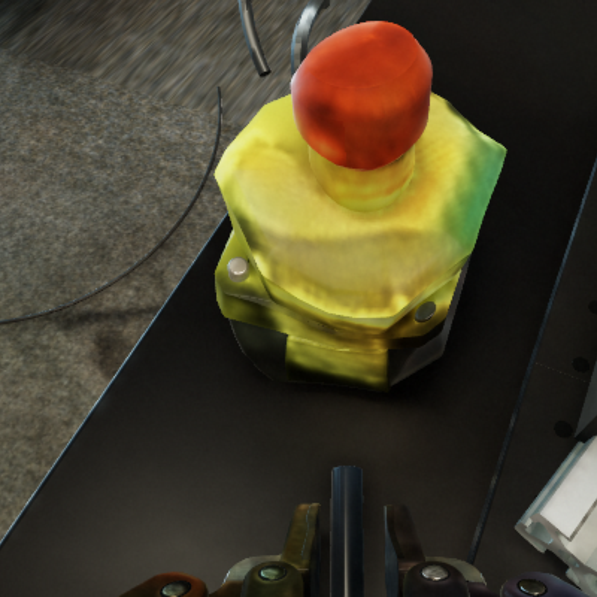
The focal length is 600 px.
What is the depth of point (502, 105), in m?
0.294
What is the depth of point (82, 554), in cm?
18.3
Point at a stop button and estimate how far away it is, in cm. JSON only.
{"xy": [311, 299], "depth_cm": 16.4}
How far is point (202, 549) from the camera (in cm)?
18.4
